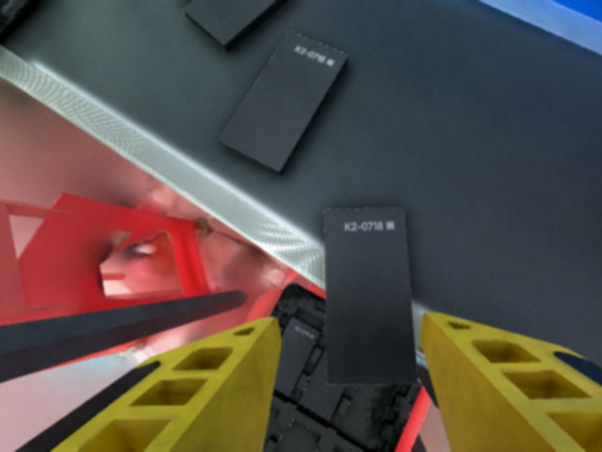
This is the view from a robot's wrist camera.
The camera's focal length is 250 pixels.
How much greater is the camera distance to the surface at x=14, y=270 than to the surface at x=462, y=359?
=> 40.4 cm
Depth check: is the surface at x=275, y=441 in front of the surface at x=383, y=328 from the camera's point of view?
=> no
For the log: distance between the surface at x=10, y=376 and the surface at x=383, y=328?
=> 41.7 cm
Depth-wise, how much farther is the surface at x=10, y=376 than the surface at x=591, y=369?
=> 28.0 cm
How far is the surface at x=462, y=359 to the surface at x=591, y=369?
=> 2.4 cm
